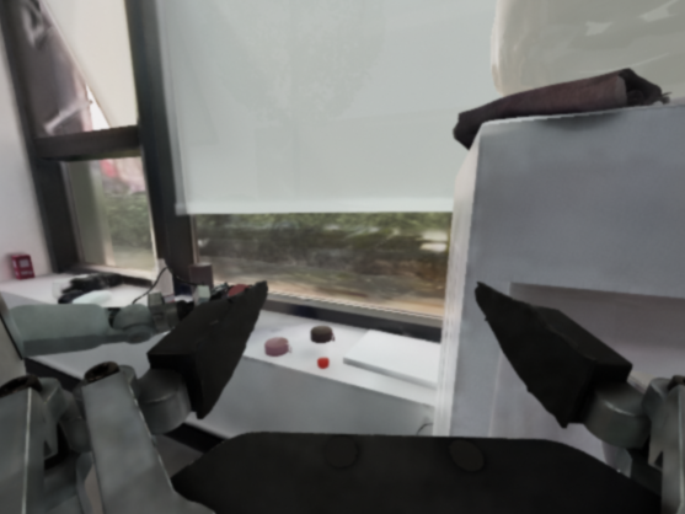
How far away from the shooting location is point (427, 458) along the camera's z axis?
0.04 m

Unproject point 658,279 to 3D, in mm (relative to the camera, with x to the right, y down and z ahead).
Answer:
(177, 13, 149)

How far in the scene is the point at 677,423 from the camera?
0.04 meters

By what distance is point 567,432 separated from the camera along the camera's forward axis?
0.688ft

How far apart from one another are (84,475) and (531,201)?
0.718 ft

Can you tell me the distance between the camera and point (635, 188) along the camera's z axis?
0.15m

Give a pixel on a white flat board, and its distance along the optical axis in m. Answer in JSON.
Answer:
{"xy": [369, 351], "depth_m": 0.748}

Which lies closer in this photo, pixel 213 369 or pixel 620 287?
pixel 213 369

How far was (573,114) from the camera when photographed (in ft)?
0.50

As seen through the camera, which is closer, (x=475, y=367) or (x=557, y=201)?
(x=557, y=201)

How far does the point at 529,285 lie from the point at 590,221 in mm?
59

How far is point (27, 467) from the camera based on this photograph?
0.114 ft

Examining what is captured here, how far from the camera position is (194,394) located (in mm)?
72

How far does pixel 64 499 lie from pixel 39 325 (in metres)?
0.79

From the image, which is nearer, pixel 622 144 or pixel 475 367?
pixel 622 144

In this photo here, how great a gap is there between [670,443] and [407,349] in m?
0.77

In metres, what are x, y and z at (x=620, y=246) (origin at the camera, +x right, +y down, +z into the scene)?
(0.159, -0.005, 0.153)

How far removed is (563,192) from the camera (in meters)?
0.16

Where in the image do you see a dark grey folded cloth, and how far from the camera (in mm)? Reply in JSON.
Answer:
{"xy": [584, 98], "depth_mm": 143}
